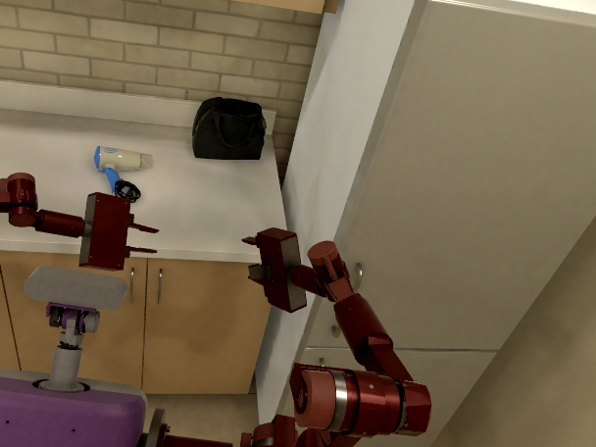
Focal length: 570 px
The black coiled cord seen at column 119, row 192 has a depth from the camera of 5.6 ft.
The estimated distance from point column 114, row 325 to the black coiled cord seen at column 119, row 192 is 1.5 ft.
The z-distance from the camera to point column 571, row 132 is 4.1 ft.
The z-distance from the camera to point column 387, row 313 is 5.2 ft.
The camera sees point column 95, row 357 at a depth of 6.4 ft.
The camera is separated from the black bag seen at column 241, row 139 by 6.4 ft.
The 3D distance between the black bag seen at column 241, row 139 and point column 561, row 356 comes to 4.0 ft.
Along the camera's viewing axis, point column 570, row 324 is 5.7 ft out.
